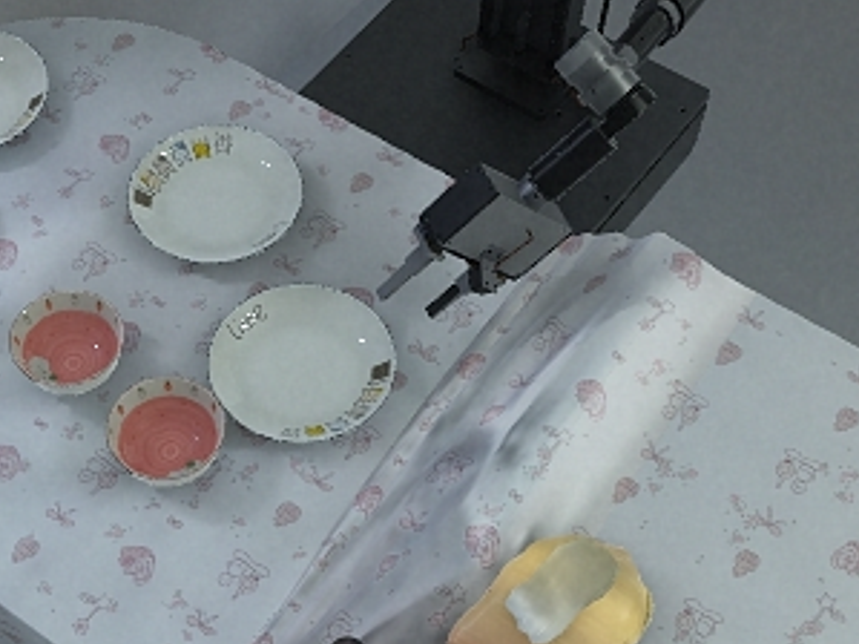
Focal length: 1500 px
Input: Ignore everything else; how wide is the pink strawberry bowl at x=79, y=343?
Output: around 0.12 meters
Input: Compute the depth of the white patterned tablecloth at x=501, y=441 in camera coordinates.
Output: around 1.50 meters
